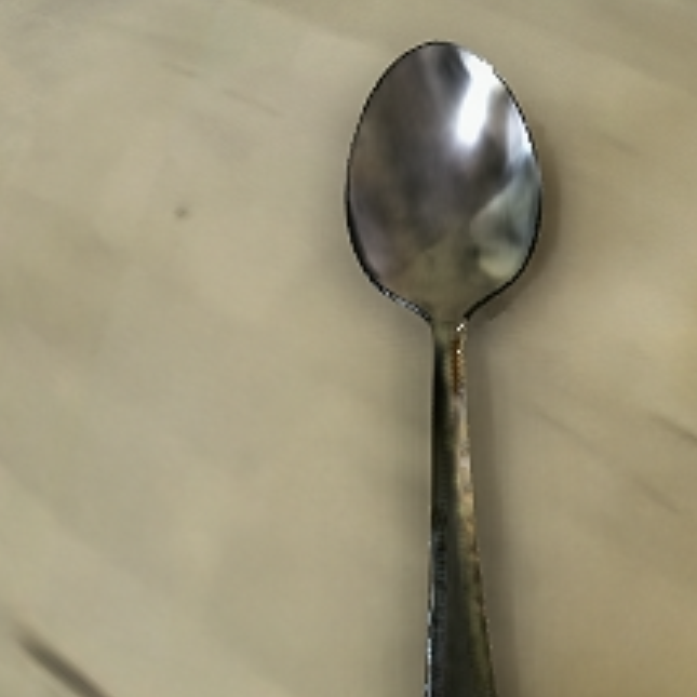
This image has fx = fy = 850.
Along the viewing direction, how far away is the point at (x=458, y=585)? (Unit: meters) Answer in JSON. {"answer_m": 0.115}
What's the distance from my viewpoint to the point at (x=403, y=209)? (Unit: meters) Answer in JSON. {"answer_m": 0.155}
Could you estimate how far the point at (x=484, y=286) is from the camera? (Unit: meters) Answer in JSON. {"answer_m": 0.143}
Along the viewing direction, how far away is the silver spoon located at (x=465, y=222)? (Unit: meters) Answer in JSON. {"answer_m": 0.153}
Distance of the point at (x=455, y=358) from the lens? (Unit: meters) Answer in JSON. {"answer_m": 0.133}
